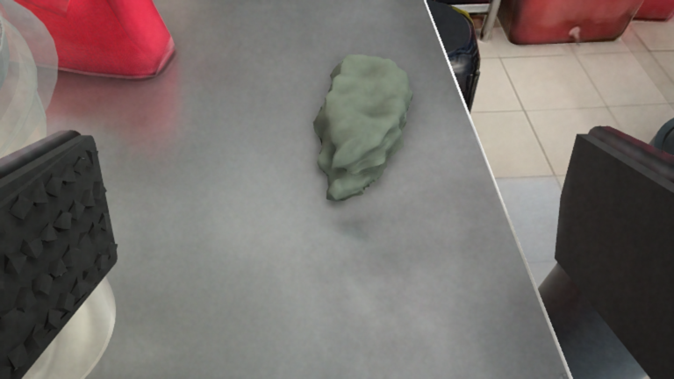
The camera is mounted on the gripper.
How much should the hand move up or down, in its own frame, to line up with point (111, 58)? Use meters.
down: 0.022
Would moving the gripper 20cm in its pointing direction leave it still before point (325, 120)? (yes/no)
yes
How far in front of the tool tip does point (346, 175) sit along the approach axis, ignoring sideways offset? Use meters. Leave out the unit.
0.273
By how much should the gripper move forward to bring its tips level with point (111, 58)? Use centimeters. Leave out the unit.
36.7
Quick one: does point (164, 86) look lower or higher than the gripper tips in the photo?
higher
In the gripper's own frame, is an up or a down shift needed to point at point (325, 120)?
down
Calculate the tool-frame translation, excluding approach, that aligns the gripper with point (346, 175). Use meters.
right: 0.006, down: 0.098
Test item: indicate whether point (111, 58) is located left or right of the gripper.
left
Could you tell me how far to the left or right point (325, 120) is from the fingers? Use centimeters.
left: 1.1
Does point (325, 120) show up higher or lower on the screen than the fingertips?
higher
